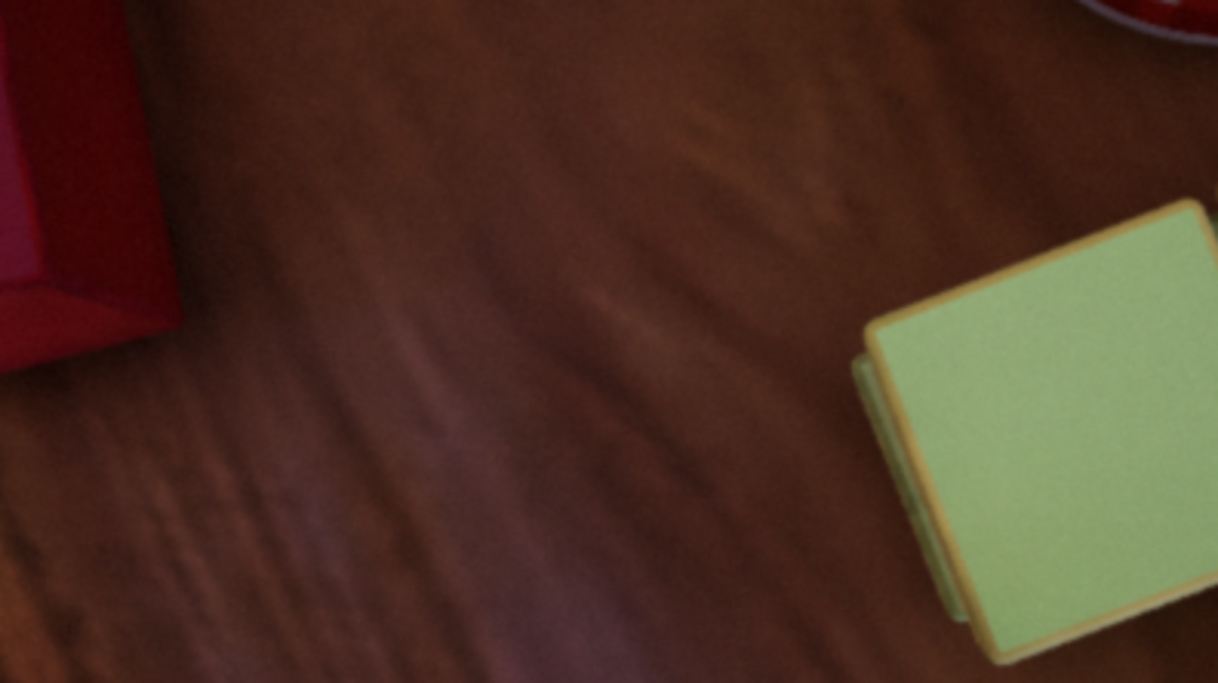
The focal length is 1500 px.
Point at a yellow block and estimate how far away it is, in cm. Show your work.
Pixel: (1176, 466)
Opposite edges: (1032, 258), (1164, 602)
Apparent size = √((1164 − 1032)² + (602 − 258)²) = 368 px
Physical size ≈ 2.9 cm
Depth = focal length × physical size ÷ apparent size = 1500 × 2.9 ÷ 368 = 11.8 cm
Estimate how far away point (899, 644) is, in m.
0.175
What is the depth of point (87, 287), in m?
0.163
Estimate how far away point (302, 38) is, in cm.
18.8
